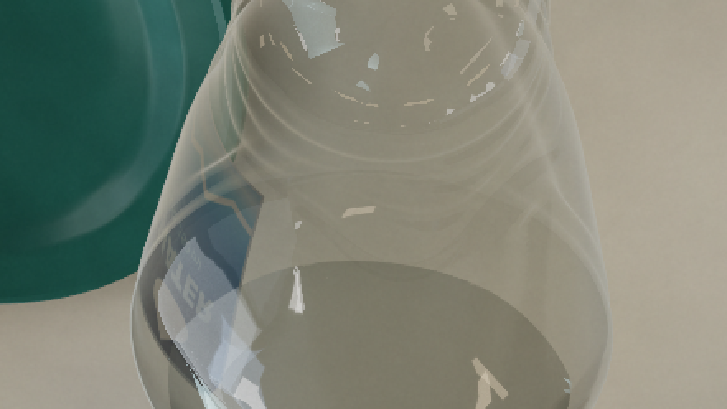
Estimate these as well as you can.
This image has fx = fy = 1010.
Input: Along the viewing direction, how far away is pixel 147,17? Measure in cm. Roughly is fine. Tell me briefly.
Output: Pixel 147,17 lies at roughly 24 centimeters from the camera.
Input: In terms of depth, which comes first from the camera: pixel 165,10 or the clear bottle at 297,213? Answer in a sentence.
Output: Of the two, pixel 165,10 and the clear bottle at 297,213, the one nearest the camera is the clear bottle at 297,213.
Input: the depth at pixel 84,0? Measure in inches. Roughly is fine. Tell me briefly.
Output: Pixel 84,0 sits 10 inches from the camera.
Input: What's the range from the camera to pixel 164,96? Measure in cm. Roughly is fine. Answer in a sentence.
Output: From the viewpoint of this photo, pixel 164,96 is 25 centimeters away.
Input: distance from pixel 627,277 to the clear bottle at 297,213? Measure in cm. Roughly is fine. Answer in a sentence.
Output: As the crow flies, pixel 627,277 to the clear bottle at 297,213 is 21 centimeters.
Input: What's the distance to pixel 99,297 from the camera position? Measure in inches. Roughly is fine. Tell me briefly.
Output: The distance between the lens and pixel 99,297 is 12 inches.
